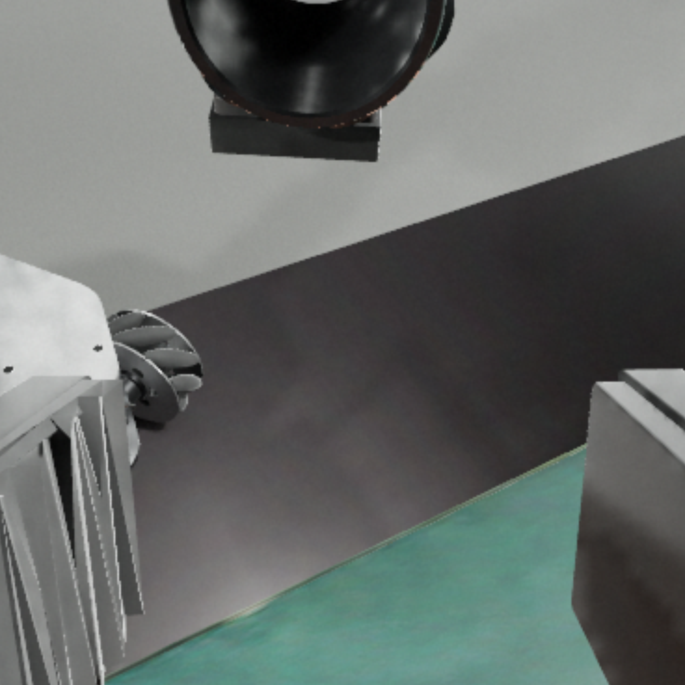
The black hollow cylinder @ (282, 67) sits 0.13 m from the camera.
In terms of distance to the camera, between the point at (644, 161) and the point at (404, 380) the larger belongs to the point at (644, 161).
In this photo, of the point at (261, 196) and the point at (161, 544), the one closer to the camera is the point at (161, 544).
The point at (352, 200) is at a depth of 1.71 m.
